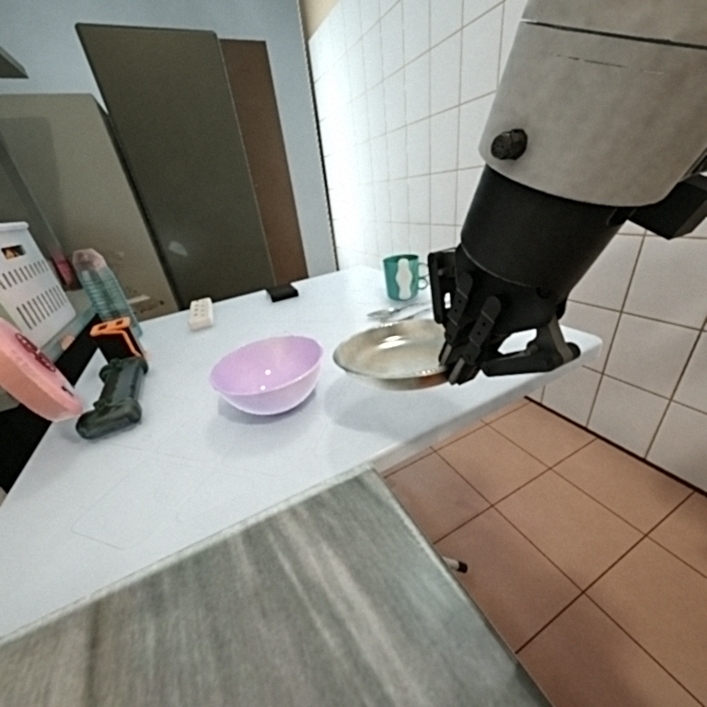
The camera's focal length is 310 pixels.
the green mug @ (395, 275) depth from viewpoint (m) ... 0.700
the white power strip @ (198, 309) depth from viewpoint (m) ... 0.824
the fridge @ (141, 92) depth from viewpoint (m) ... 0.951
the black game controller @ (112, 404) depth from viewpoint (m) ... 0.438
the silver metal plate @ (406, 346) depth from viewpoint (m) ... 0.408
